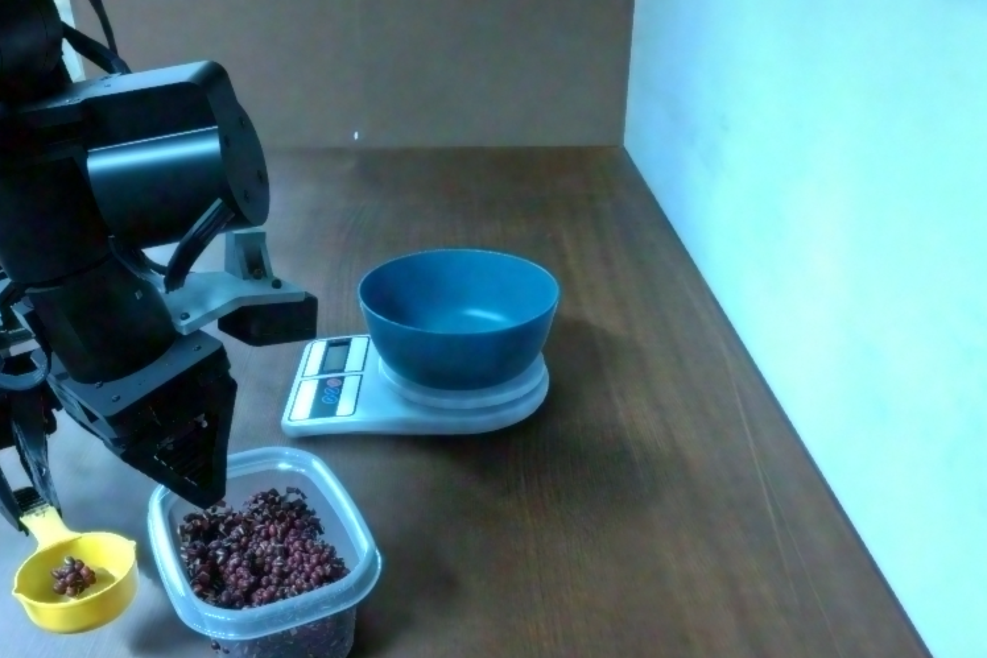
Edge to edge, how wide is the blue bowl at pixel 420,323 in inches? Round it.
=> 6
